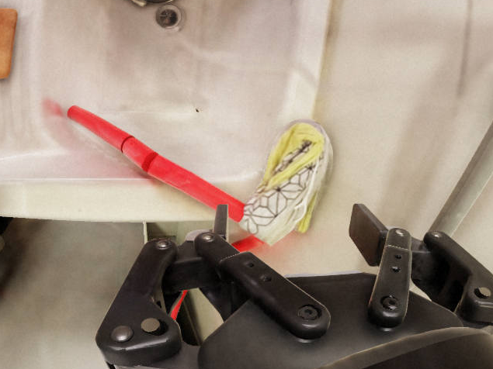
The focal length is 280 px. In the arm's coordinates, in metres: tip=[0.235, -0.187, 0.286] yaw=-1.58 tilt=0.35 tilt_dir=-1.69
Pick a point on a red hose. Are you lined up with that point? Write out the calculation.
Red hose: pixel (178, 178)
Spot straight below the gripper: (191, 127)
Offset right in the image ~ -0.053 m
Offset up in the image ~ -0.007 m
Image right, in the arm's axes = (cos(yaw), sin(yaw)) = (cos(-1.58), sin(-1.58)) = (-0.009, -1.000)
Image up, in the arm's axes = (-sin(yaw), cos(yaw)) = (1.000, -0.009)
Move = offset right * image right + offset up * image up = -0.053 * (-0.009, -1.000) + (-0.007) * (1.000, -0.009) = (-0.007, 0.053) m
Target = tip + move = (0.235, -0.187) + (-0.007, 0.053) = (0.228, -0.134) m
Distance to move = sqrt((-0.007)**2 + 0.053**2) = 0.053 m
Lined up (within 0.02 m)? 0.053 >= 0.02, so no
